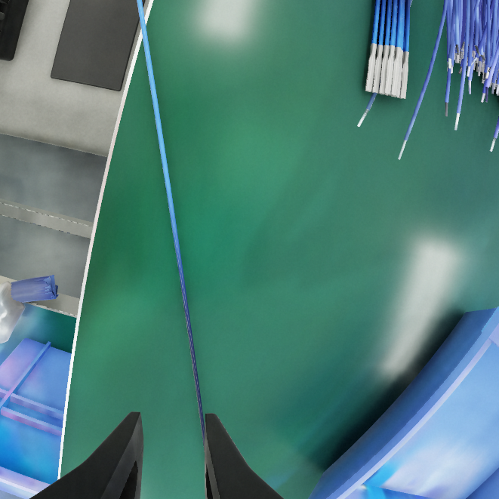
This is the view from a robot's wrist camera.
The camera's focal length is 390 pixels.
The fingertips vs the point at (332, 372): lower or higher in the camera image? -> The fingertips are lower in the camera image.
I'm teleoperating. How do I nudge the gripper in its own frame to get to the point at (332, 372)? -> The hand-frame displacement from the fingertips to the point at (332, 372) is 6.6 centimeters to the right, 1.7 centimeters down and 4.5 centimeters forward.
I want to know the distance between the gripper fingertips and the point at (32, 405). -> Approximately 31.8 centimeters.
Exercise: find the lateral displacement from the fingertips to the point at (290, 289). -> Best guess: 4.2 centimeters to the right.
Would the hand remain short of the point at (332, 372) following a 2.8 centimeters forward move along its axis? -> yep
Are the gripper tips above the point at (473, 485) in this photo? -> Yep.
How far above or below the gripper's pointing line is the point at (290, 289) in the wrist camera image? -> Just 2.4 centimeters up.
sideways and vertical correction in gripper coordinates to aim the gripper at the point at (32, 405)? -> You'd move 15.9 centimeters to the left and 18.7 centimeters down.
